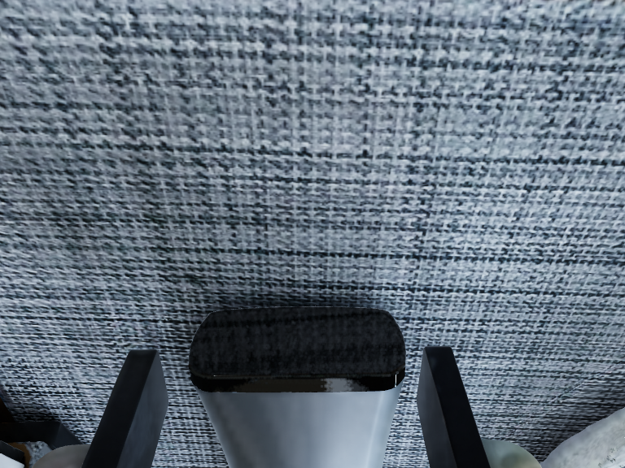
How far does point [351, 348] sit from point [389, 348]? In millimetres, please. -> 9 mm
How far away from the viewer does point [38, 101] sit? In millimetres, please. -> 104 mm
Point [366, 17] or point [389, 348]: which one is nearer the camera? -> point [366, 17]
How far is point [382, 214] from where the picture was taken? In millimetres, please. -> 122 mm
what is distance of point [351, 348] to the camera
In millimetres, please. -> 122 mm
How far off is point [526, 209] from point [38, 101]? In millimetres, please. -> 108 mm
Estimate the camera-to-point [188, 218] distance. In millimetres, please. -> 123 mm
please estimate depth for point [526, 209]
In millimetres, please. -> 120 mm
